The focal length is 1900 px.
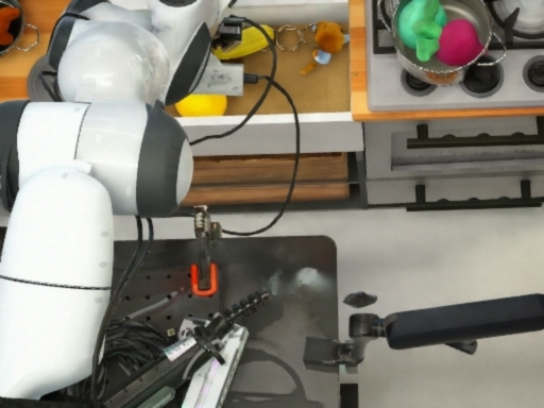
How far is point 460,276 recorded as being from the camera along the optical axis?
3023mm

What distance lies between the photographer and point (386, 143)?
8.697ft

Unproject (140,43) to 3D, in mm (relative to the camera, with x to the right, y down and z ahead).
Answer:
(-138, -169, 1994)

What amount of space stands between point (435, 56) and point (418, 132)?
0.125 metres

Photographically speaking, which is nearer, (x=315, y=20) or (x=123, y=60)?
(x=123, y=60)

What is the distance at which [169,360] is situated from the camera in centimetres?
220.9

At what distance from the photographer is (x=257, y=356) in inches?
90.40

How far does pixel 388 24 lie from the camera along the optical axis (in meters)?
2.497

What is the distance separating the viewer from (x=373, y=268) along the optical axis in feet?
9.963

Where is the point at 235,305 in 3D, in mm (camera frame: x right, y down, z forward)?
(-43, 119, 2230)

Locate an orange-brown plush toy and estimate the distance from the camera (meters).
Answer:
[336,37], 2.602 meters

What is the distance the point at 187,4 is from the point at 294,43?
413mm

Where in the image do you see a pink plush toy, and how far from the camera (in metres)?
[459, 38], 2.425 metres

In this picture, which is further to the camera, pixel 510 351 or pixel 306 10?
pixel 510 351

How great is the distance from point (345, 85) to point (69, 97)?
71.3 cm

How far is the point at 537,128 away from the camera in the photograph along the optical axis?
2637mm

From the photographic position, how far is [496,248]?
3031 millimetres

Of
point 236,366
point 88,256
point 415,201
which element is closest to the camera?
point 88,256

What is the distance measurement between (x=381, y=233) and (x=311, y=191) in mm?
163
